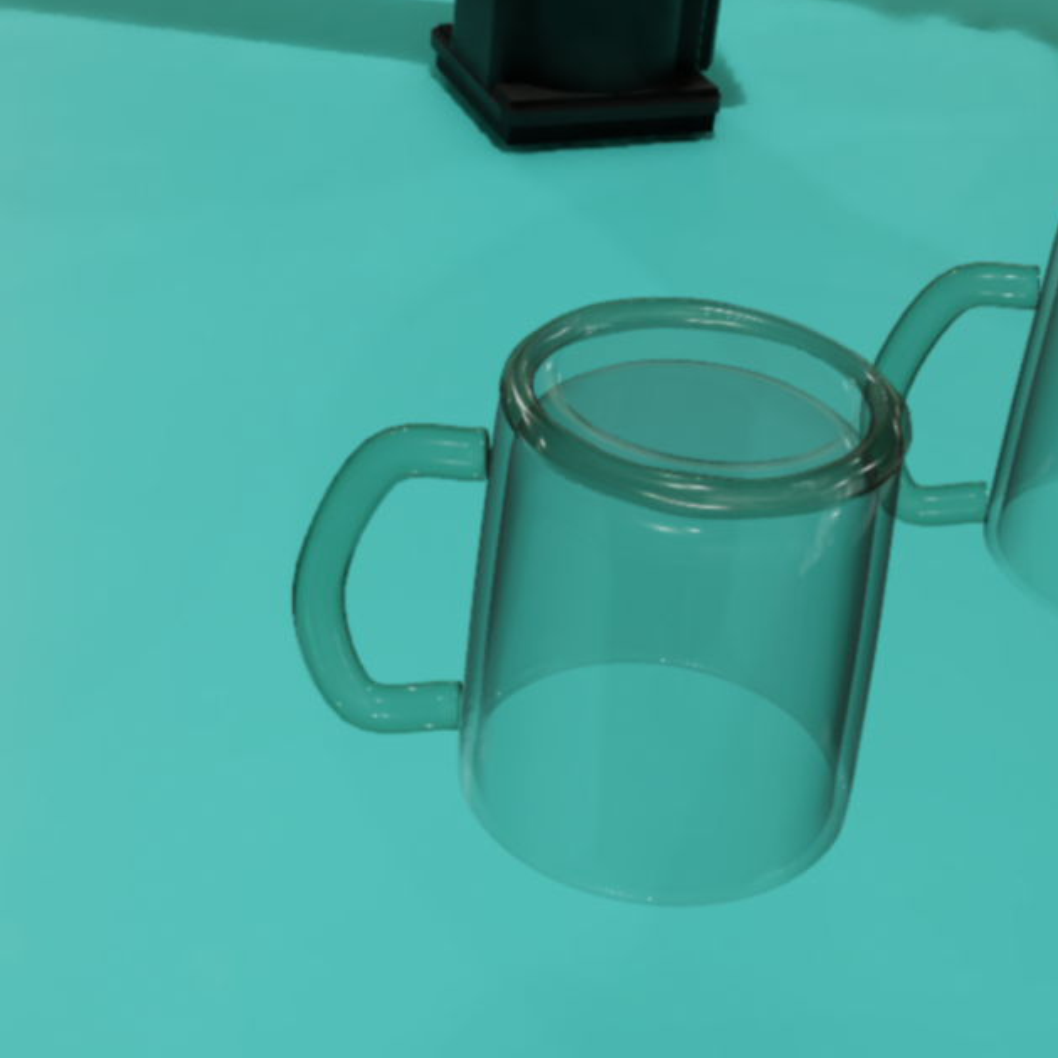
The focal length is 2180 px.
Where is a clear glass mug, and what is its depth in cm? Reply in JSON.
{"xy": [671, 465], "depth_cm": 30.1}
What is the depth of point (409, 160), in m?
0.570
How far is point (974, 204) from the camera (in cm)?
58.4
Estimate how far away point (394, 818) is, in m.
0.344
